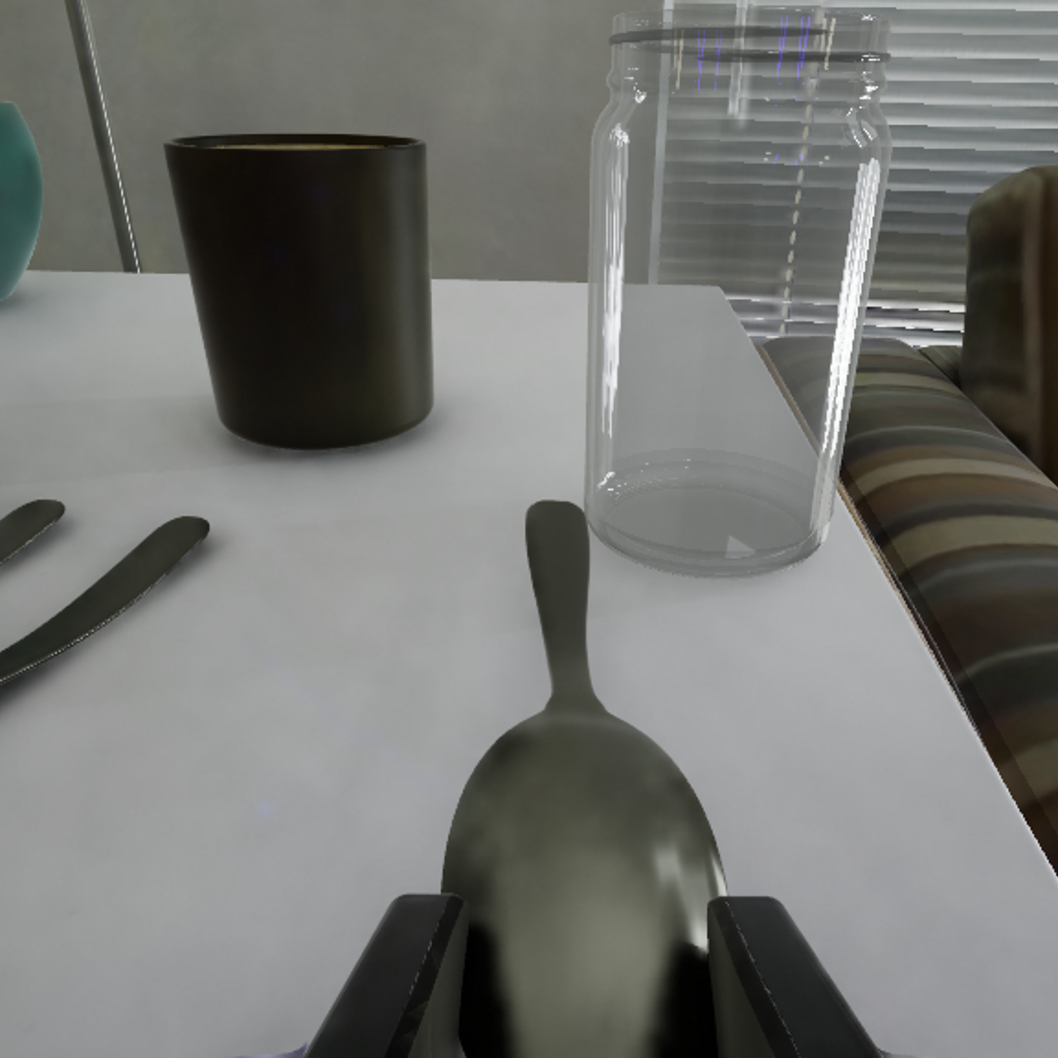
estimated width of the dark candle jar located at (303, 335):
82 mm.
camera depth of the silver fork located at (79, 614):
225 mm.
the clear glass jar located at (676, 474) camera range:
233 mm.
